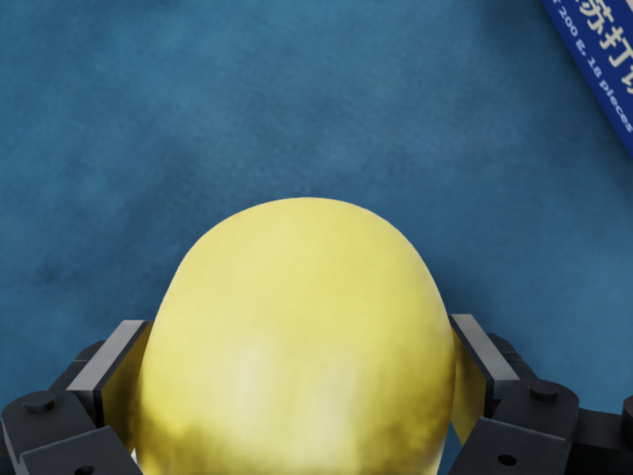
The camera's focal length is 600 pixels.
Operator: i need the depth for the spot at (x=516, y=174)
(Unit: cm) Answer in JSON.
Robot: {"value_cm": 22.8}
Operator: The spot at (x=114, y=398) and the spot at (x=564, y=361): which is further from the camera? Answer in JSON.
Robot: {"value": "spot at (x=564, y=361)"}
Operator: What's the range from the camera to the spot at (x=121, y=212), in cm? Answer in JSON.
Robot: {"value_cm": 22.3}
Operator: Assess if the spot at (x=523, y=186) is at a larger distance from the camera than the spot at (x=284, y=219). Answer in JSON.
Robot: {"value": true}
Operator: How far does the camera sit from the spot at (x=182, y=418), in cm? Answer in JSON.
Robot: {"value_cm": 10.9}
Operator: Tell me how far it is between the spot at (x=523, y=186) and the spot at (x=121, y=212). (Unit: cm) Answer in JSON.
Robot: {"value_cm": 15.2}
